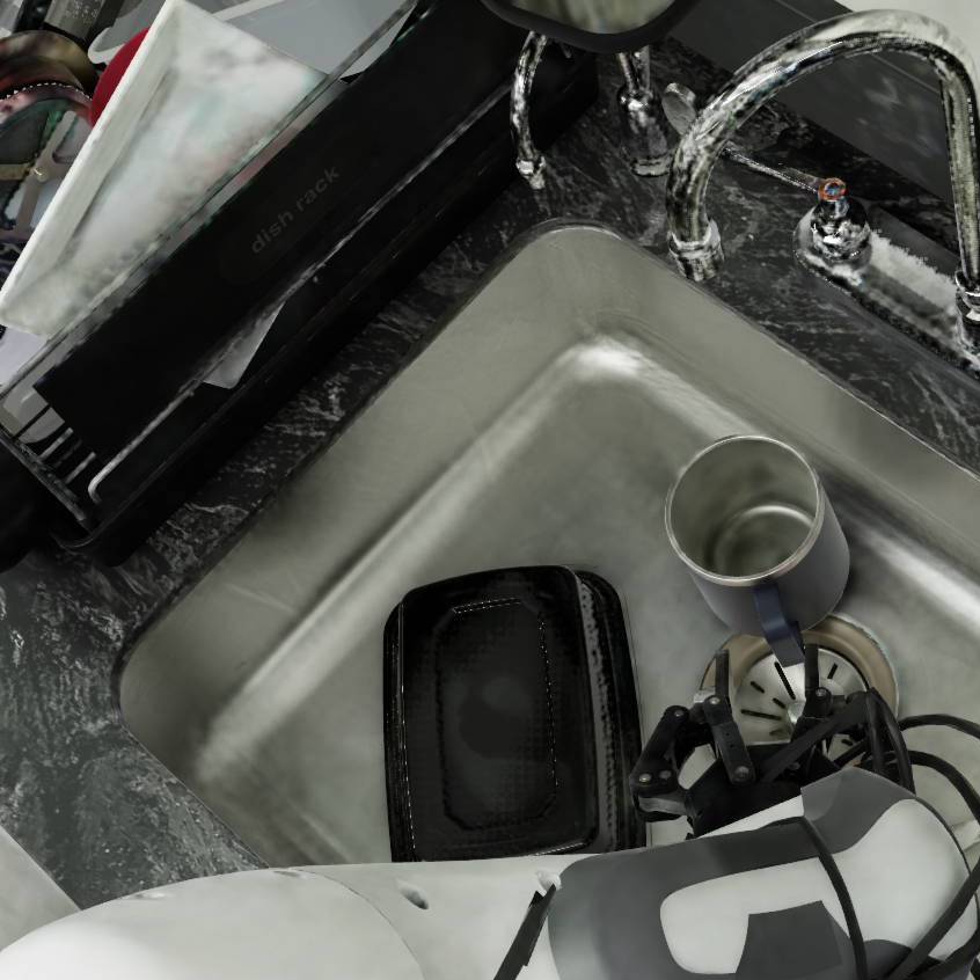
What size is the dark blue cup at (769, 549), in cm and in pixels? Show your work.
True size ≈ 12.6 cm
Edge pixels: (704, 446), (816, 623)
Size in pixels = √((816 - 704)² + (623 - 446)²) = 209 px
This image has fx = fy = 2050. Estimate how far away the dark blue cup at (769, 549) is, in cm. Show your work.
Distance from the camera = focal length × true size / size in pixels = 2050 × 12.6 / 209 = 123.6 cm
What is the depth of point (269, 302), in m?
1.118
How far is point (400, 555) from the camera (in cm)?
128.3
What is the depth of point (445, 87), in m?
1.117
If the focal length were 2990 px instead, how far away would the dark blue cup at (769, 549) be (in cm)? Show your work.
Distance from the camera = focal length × true size / size in pixels = 2990 × 12.6 / 209 = 180.3 cm
